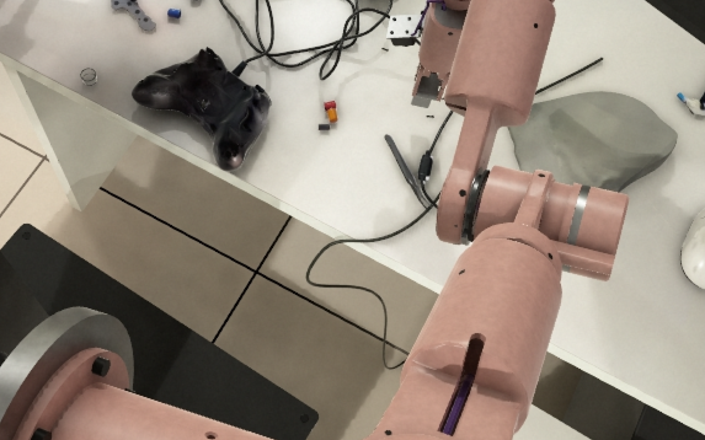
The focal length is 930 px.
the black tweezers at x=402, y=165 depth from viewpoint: 107.5 cm
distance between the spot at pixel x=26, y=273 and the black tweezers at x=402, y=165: 69.9 cm
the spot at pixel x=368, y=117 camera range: 110.4 cm
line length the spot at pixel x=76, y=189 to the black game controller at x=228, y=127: 83.3 cm
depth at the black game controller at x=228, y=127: 103.3 cm
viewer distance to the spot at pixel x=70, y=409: 48.8 cm
